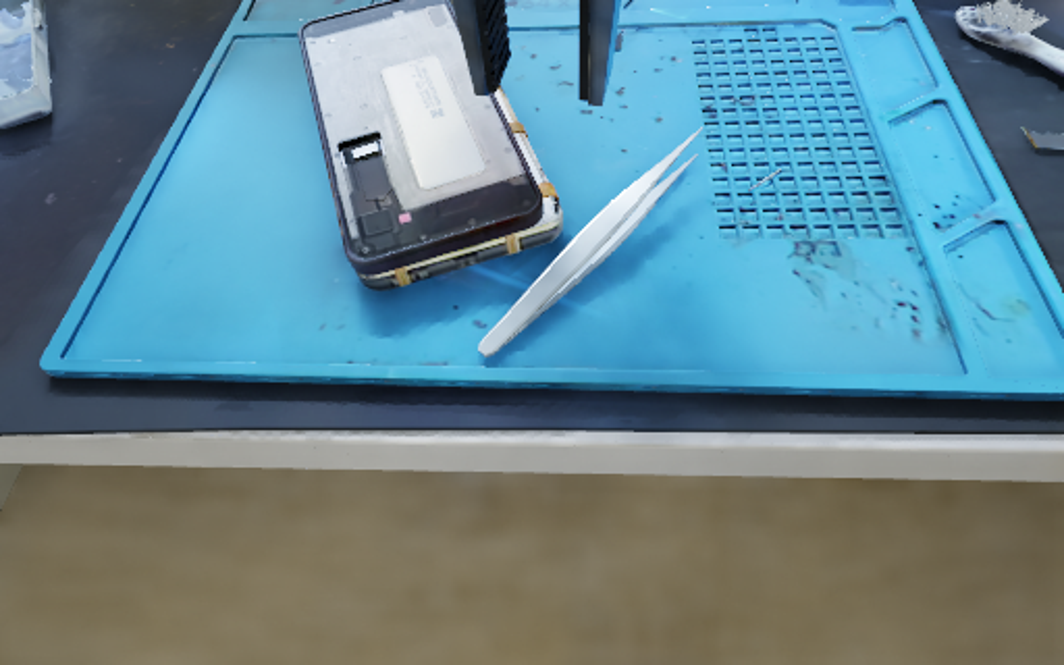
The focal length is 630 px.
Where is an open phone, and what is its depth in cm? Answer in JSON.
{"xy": [420, 113], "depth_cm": 24.5}
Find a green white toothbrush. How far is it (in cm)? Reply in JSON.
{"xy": [994, 32], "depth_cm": 27.0}
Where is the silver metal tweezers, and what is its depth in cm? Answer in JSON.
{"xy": [551, 281], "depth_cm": 20.9}
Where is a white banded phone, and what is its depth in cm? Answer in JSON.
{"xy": [555, 213], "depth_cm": 22.1}
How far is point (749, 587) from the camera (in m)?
0.87
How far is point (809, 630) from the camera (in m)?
0.83
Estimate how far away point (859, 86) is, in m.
0.26
